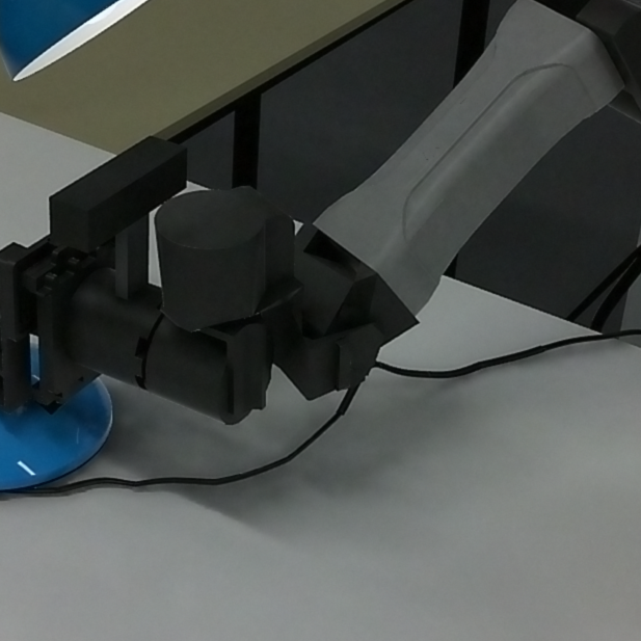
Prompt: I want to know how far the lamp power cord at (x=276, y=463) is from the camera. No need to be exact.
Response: Seen from the camera, the lamp power cord at (x=276, y=463) lies at a depth of 38 inches.

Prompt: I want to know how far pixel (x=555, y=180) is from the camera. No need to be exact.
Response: Seen from the camera, pixel (x=555, y=180) lies at a depth of 113 inches.

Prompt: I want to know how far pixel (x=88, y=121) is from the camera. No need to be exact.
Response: Seen from the camera, pixel (x=88, y=121) lies at a depth of 57 inches.

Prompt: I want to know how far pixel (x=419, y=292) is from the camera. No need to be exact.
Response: Seen from the camera, pixel (x=419, y=292) lies at a depth of 36 inches.

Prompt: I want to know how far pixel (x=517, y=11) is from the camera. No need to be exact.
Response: Seen from the camera, pixel (x=517, y=11) lies at a depth of 37 inches.

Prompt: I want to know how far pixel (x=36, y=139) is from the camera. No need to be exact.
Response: Seen from the camera, pixel (x=36, y=139) lies at a depth of 51 inches.

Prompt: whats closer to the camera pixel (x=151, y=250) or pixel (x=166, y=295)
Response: Checking pixel (x=151, y=250) against pixel (x=166, y=295), the one with less depth is pixel (x=166, y=295).

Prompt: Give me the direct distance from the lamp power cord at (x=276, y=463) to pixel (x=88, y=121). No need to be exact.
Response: The real-world distance between the lamp power cord at (x=276, y=463) and pixel (x=88, y=121) is approximately 23 inches.

